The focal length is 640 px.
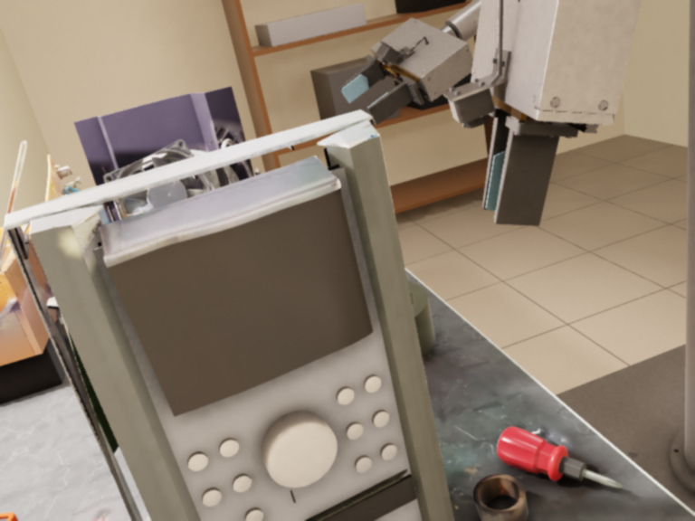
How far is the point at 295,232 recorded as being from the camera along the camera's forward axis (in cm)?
31.7

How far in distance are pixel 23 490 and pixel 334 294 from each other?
450 mm

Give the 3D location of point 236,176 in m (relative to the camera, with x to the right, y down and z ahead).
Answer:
(-0.107, -0.081, 0.619)

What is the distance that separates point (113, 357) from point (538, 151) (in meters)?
0.28

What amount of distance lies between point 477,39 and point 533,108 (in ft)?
0.47

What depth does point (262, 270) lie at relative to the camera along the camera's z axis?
1.035ft

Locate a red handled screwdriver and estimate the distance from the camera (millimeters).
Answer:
(537,453), 486 millimeters

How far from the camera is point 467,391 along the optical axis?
2.008ft

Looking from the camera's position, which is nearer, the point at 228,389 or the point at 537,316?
the point at 228,389

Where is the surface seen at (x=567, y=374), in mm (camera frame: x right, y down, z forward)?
(622, 321, 1812)

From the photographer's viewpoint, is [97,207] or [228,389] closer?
[97,207]

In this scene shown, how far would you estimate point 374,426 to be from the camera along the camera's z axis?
0.39 metres

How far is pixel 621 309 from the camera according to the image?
206.0cm

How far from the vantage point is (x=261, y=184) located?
1.050 ft

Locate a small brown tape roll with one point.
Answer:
(503,487)

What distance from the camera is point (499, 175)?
448 millimetres

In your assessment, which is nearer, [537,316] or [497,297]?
[537,316]

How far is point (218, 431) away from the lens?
0.35m

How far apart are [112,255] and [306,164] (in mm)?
106
